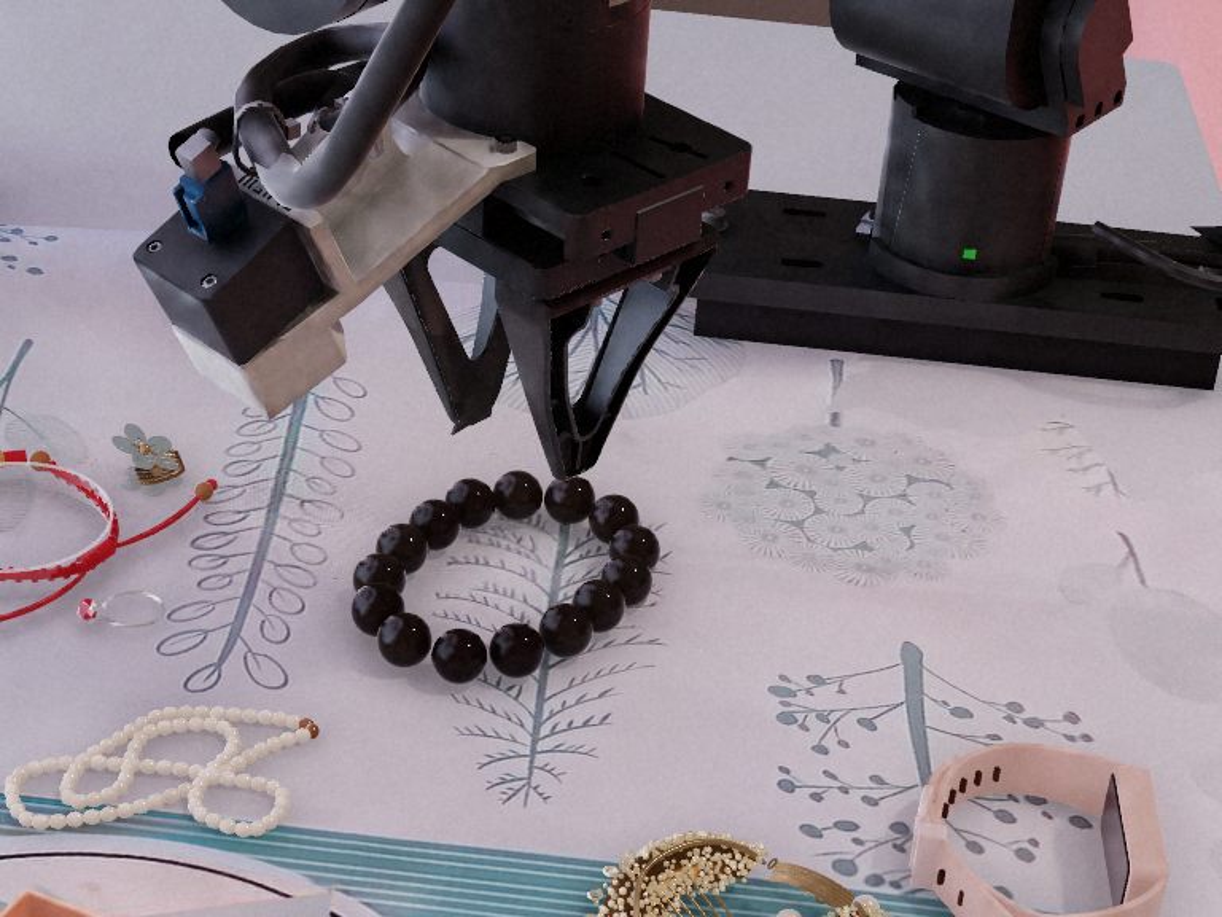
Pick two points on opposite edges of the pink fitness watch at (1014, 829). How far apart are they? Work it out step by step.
Actual size ≈ 6.2 cm
Opposite edges: (913, 829), (1161, 829)
Apparent size = 1161 - 913 = 248 px
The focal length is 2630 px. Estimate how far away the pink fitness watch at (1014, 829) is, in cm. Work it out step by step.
Depth = focal length × actual size / apparent size = 2630 × 6.2 / 248 = 65.8 cm
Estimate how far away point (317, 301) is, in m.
0.625
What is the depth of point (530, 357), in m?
0.669
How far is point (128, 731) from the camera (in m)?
0.698
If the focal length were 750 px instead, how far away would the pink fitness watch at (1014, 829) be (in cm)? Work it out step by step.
Depth = focal length × actual size / apparent size = 750 × 6.2 / 248 = 18.8 cm
